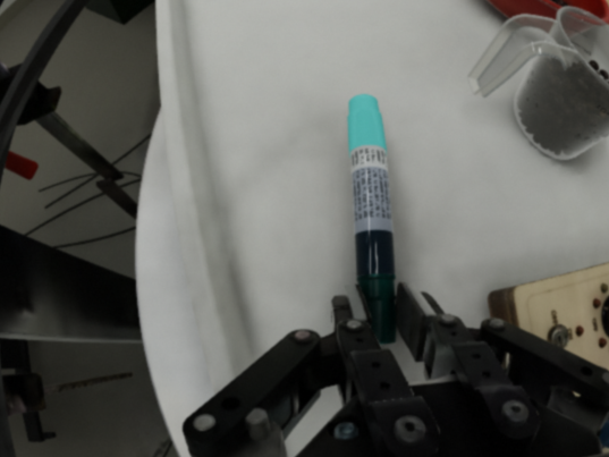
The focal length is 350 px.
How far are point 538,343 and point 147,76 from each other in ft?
4.629

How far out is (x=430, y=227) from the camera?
195 millimetres

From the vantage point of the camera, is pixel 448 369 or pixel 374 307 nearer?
pixel 448 369

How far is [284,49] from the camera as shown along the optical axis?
0.784 feet

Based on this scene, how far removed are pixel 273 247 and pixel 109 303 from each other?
34.7 centimetres

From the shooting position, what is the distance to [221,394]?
0.083 m

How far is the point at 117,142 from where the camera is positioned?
1079 mm

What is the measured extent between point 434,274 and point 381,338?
58mm

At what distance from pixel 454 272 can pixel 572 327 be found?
0.251 ft

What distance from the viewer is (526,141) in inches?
8.41

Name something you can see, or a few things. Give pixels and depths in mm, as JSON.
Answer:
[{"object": "clear jug", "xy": [575, 102], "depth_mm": 154}]

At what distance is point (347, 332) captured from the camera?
0.374 feet

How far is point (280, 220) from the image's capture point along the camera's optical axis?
0.198 metres

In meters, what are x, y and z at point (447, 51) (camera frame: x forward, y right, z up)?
(0.239, 0.112, 0.142)

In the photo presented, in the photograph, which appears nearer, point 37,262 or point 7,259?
point 7,259

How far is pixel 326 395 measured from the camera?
0.168 meters

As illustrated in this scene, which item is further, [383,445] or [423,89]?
[423,89]

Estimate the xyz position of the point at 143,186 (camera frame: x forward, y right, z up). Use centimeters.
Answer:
(21.2, -10.5, 2.9)
